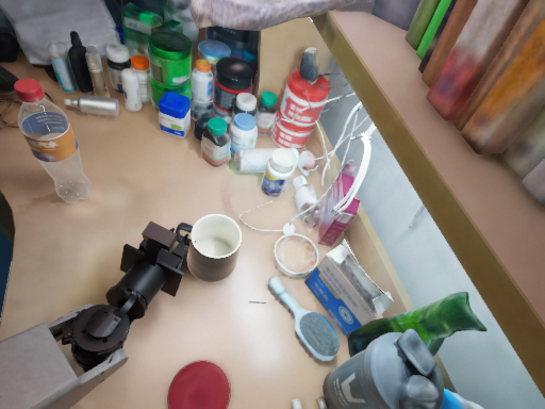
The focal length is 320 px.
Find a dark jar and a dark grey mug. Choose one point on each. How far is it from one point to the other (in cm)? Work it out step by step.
Dark jar: pixel (230, 79), depth ≈ 76.2 cm
Dark grey mug: pixel (208, 238), depth ≈ 64.7 cm
Gap in the image plane ≈ 36.8 cm
Depth gap = 76.2 − 64.7 = 11.5 cm
Straight-line distance = √(gap in the image plane² + depth gap²) = √(36.8² + 11.5²) = 38.6 cm
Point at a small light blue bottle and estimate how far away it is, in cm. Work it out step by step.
Location: (63, 68)
Edge pixels: (53, 38), (72, 92)
Size in pixels = √((72 − 53)² + (92 − 38)²) = 57 px
Actual size ≈ 12.8 cm
Depth = focal length × actual size ÷ size in pixels = 320 × 12.8 ÷ 57 = 71.9 cm
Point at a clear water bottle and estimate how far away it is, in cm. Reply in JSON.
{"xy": [59, 157], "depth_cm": 52.5}
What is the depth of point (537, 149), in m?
0.18
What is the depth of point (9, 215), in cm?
105.3
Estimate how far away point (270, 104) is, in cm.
79.3
